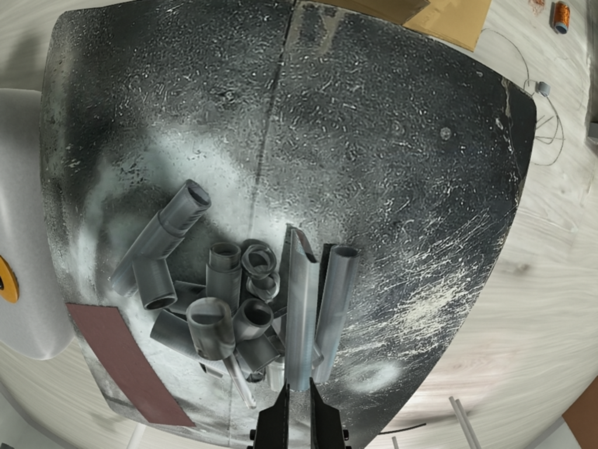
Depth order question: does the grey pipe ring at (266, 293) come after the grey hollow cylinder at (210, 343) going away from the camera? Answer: yes
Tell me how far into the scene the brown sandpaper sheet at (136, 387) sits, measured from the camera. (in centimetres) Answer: The camera is 28.3 cm from the brown sandpaper sheet at (136, 387).
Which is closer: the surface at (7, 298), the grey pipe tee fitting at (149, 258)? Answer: The grey pipe tee fitting at (149, 258) is nearer the lens.
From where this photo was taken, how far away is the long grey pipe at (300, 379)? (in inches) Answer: I'd estimate 7.0 in.
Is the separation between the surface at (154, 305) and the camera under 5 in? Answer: no
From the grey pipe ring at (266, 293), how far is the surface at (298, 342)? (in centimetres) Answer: ~5.1 cm
